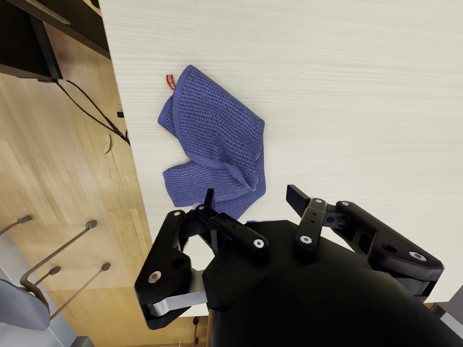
With respect to the gripper tips, the lateral displacement of the surface at 112,8 is 17.4 centimeters left.
The gripper is lined up with the purple cloth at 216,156 once it moves 4.1 centimeters left and 3.7 centimeters up.
For the TCP to aim directly at the surface at 338,122, the required in-plane correction is 17.3 centimeters right and 8.4 centimeters up.
In this image, the surface at 159,136 sits on the gripper's left.
In the gripper's forward direction, the gap from the tips to the surface at 338,122 measures 8.8 centimeters.
